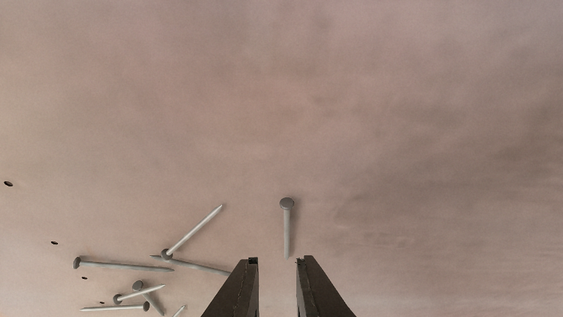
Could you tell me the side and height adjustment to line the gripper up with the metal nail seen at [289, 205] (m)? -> right 0.004 metres, up 0.016 metres
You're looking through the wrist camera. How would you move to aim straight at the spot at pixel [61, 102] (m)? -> left 0.053 metres, up 0.052 metres
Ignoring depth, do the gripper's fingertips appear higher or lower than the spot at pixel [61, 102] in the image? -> lower
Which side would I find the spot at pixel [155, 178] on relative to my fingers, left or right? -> left
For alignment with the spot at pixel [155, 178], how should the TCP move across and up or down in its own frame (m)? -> left 0.037 metres, up 0.025 metres
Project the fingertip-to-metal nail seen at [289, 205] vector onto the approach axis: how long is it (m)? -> 0.013 metres
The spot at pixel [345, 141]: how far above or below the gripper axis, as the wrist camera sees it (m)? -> up 0.039 metres
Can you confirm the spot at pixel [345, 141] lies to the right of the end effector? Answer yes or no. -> yes
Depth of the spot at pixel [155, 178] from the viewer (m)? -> 0.097 metres
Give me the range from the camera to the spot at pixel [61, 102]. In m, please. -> 0.078 metres
